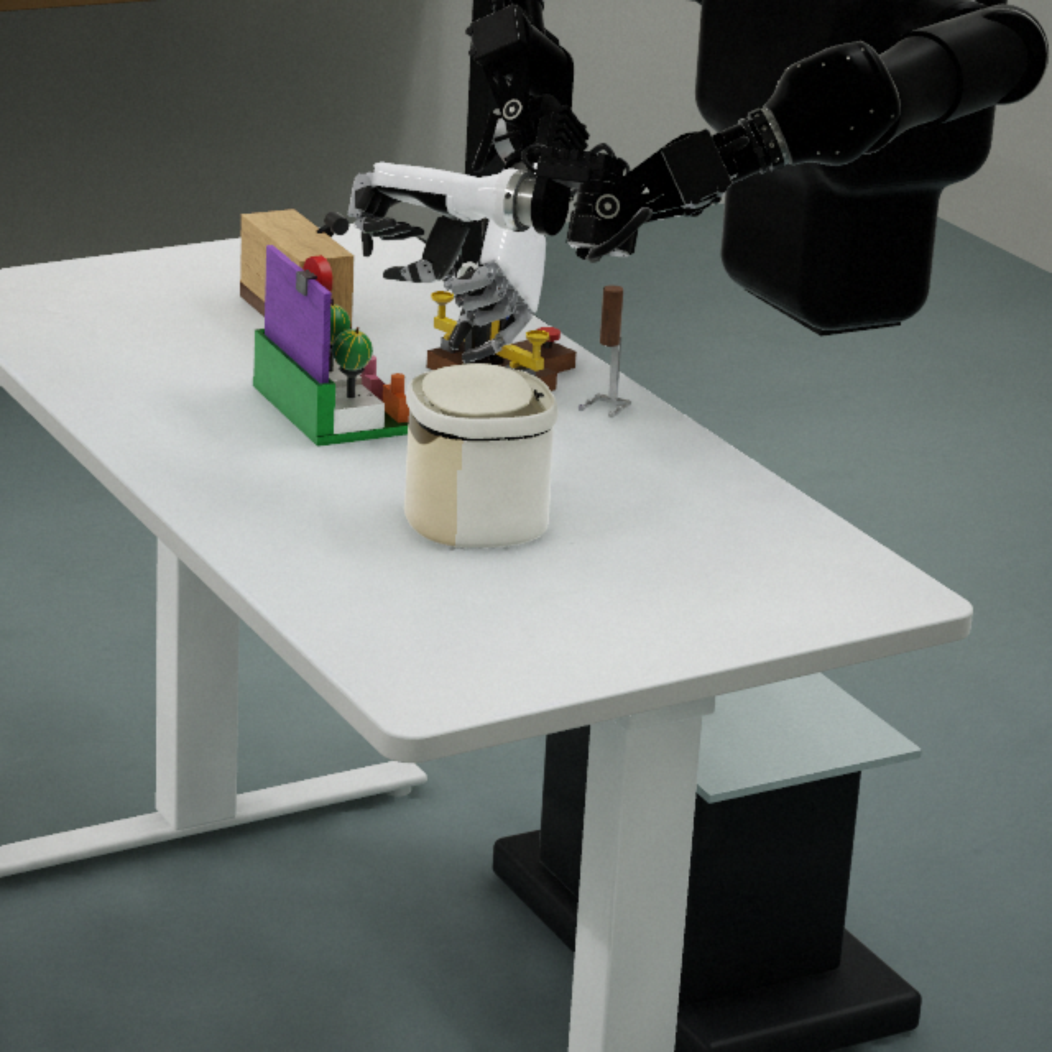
The cream container @ (498, 452) is roughly 0.13 metres across.
Looking through the camera, the cream container @ (498, 452) is about 2.75 metres away.
